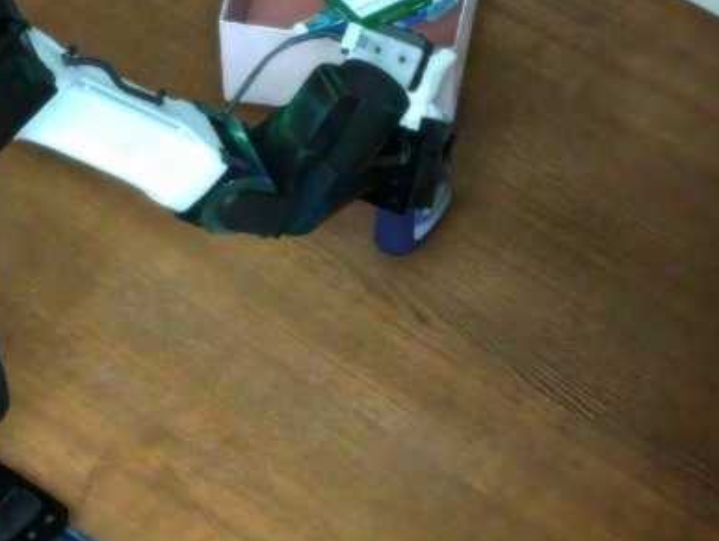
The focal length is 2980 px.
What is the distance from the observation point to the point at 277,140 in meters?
2.074

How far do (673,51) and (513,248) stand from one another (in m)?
0.258

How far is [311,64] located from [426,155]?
26.3cm

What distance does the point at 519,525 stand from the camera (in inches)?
86.16

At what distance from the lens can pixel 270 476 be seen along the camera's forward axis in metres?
2.215

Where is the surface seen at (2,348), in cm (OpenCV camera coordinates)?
(-27.5, 6.0, 229.3)

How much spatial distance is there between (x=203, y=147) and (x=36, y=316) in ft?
1.202

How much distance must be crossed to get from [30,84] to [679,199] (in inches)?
27.95

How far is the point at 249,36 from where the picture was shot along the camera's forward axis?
7.870 feet

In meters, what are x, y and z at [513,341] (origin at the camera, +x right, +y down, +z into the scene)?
(0.118, 0.054, 2.300)

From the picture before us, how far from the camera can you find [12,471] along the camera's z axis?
218.1 centimetres

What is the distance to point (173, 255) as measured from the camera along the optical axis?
235.5cm

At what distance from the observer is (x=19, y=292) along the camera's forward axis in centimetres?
232.9

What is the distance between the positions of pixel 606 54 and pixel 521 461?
431 mm

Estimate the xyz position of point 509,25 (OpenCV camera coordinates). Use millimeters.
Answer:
(127, -207, 2522)

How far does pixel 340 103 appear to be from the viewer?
203.6cm

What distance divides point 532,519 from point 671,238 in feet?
0.975

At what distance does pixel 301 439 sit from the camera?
7.342 feet
